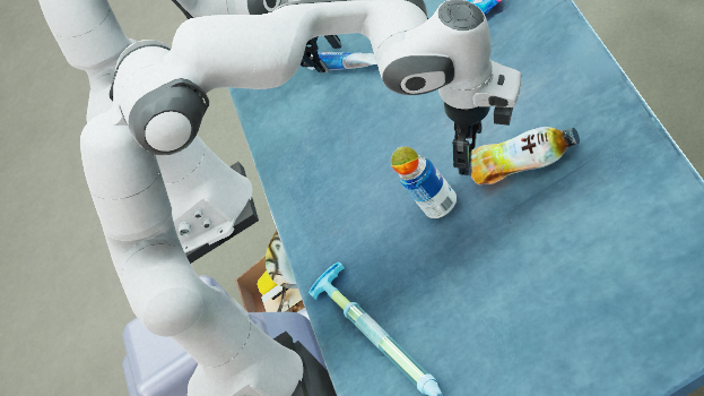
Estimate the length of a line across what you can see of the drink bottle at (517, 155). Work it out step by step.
Real span ≈ 5.9 cm
Edges: (512, 138), (523, 170)
Span in pixels = sqrt((523 - 512)^2 + (170 - 138)^2) = 34 px
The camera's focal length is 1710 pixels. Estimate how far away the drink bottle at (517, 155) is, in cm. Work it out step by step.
Depth = focal length * real span / span in pixels = 1710 * 5.9 / 34 = 296.7 cm
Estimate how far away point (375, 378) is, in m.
2.822
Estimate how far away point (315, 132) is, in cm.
334.1
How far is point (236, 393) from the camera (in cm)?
282.4
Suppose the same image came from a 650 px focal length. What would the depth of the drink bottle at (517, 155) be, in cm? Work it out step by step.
Depth = focal length * real span / span in pixels = 650 * 5.9 / 34 = 112.8 cm
